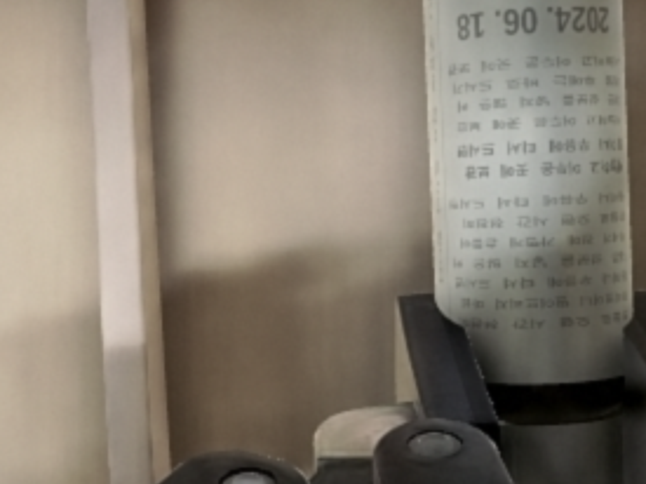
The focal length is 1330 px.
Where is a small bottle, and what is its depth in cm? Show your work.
Position in the image: (492, 135)
Endpoints: (430, 150), (626, 143)
Span in the image = √((626 - 430)² + (150 - 143)²) = 196 px
Real span ≈ 2.3 cm
Distance = focal length × real span / span in the image = 1330 × 2.3 / 196 = 15.6 cm
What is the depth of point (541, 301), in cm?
15.3
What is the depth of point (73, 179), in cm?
19.2
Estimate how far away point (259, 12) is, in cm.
19.3
